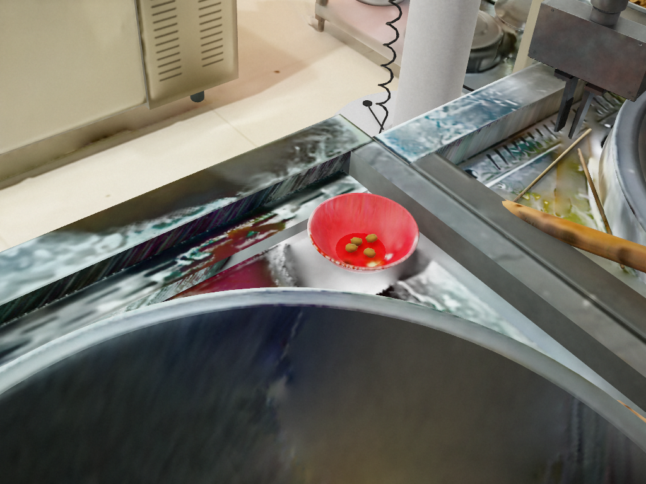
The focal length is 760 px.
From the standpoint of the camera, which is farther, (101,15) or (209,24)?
(209,24)

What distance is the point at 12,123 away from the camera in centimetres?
207.2

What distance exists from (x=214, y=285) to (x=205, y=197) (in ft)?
0.407

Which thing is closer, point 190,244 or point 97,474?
point 97,474

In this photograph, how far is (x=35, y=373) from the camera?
0.779m

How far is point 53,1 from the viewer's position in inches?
76.51

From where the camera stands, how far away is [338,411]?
87.2 cm

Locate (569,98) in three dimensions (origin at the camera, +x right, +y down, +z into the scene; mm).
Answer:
(359, -209, 1103)

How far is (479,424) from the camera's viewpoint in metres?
0.836

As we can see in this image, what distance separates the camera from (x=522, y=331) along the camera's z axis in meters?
0.928

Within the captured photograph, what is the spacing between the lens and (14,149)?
7.084 ft

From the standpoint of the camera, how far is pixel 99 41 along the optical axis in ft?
6.873

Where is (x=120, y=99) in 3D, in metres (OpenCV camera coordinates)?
(-0.601, -0.425, 2.252)

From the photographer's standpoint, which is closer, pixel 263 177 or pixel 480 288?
pixel 480 288

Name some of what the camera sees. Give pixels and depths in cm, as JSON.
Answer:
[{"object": "lidded pot", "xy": [475, 63], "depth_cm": 256.8}, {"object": "red bowl", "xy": [325, 232], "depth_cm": 101.7}, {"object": "long chopstick", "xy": [601, 210], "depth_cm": 109.8}]

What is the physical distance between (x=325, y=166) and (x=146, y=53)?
132.5 centimetres

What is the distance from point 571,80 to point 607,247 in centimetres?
26.7

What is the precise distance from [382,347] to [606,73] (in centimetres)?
49.6
